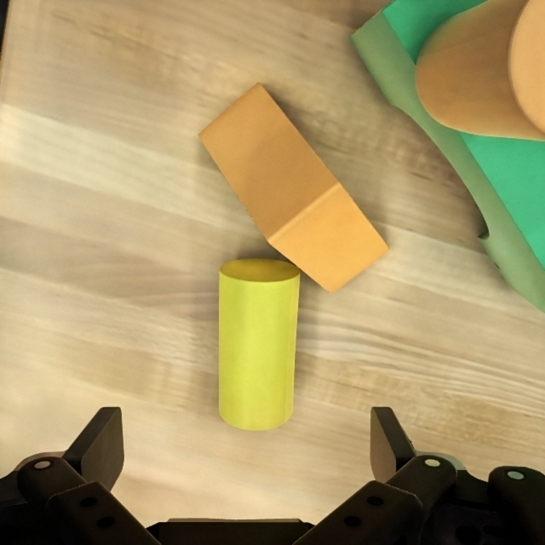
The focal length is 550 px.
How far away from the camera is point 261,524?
0.393 ft

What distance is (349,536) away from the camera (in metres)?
0.104

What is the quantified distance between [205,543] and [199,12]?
218 mm

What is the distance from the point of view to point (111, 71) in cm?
25.3

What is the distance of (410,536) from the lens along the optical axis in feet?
0.383

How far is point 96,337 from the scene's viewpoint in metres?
0.292

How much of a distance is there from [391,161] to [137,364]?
6.62 inches

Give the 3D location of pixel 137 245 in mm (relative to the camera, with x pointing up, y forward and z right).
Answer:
(13, 278, -68)

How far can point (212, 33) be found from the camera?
249mm

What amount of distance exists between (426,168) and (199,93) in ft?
0.373

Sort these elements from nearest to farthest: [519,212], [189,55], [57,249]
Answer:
[519,212], [189,55], [57,249]

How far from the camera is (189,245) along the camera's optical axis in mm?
278

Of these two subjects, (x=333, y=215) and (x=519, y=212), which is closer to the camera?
(x=519, y=212)

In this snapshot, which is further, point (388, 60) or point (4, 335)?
point (4, 335)

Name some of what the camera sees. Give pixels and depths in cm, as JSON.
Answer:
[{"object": "yellow cylinder", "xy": [255, 389], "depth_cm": 25.9}, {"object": "orange triangular block", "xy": [285, 196], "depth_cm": 22.7}]

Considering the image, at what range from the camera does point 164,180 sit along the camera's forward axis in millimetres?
268

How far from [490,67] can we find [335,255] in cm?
14.1

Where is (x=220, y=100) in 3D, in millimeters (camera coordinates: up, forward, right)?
(80, 258, -24)
